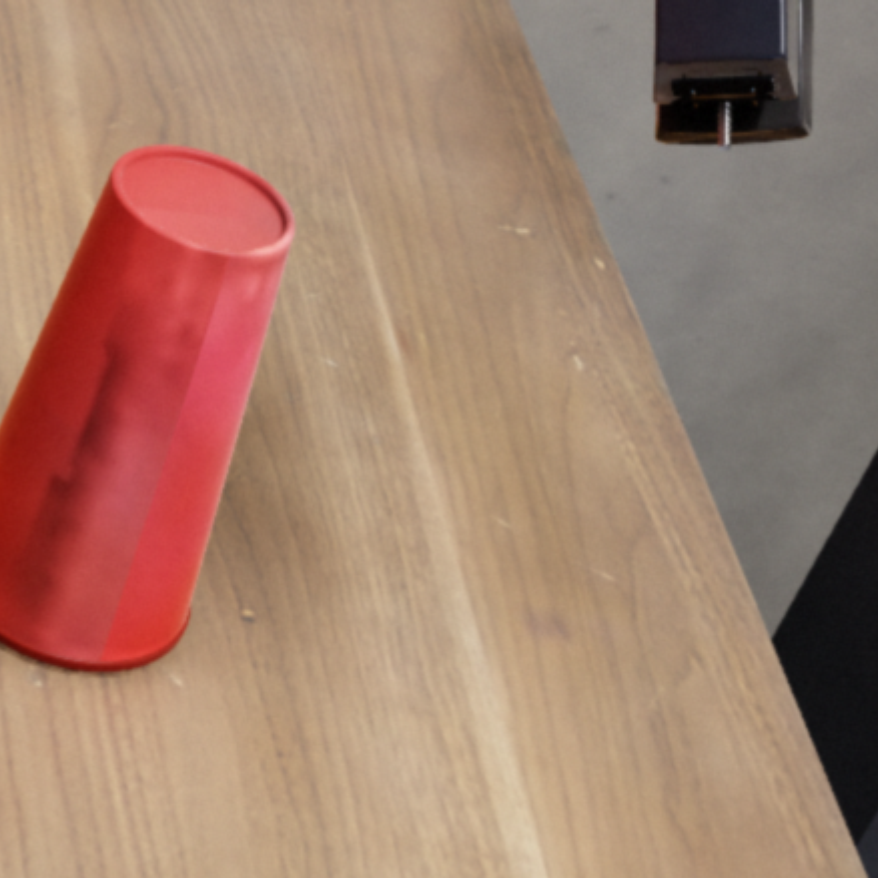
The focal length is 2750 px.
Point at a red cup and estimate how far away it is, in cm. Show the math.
Position in the image: (179, 359)
Edge pixels: (45, 663), (185, 146)
Size in pixels = √((185 − 45)² + (663 − 146)²) = 536 px
True size ≈ 14.9 cm
Distance from the camera = focal length × true size ÷ size in pixels = 2750 × 14.9 ÷ 536 = 76.4 cm
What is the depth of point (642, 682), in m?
0.855
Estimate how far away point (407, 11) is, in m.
1.185
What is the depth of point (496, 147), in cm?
111.0
